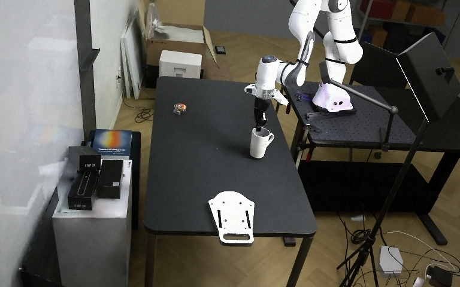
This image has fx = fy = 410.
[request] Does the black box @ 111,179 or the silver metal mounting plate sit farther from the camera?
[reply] black box
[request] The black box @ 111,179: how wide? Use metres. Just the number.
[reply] 0.11
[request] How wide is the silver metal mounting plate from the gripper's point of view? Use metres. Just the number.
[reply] 0.16
